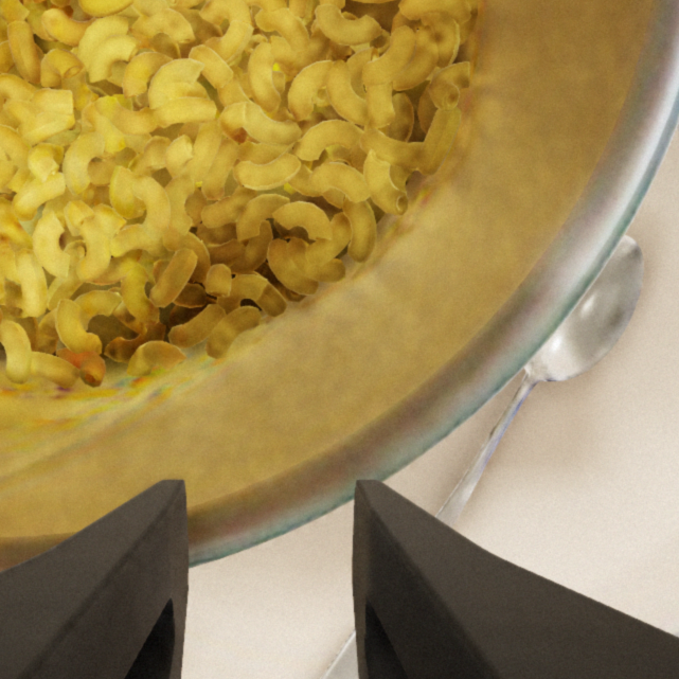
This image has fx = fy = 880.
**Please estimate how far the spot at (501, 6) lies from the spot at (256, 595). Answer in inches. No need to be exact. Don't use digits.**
six inches

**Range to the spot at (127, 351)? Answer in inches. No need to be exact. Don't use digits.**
eight inches

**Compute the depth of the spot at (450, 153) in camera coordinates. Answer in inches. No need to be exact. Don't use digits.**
eight inches

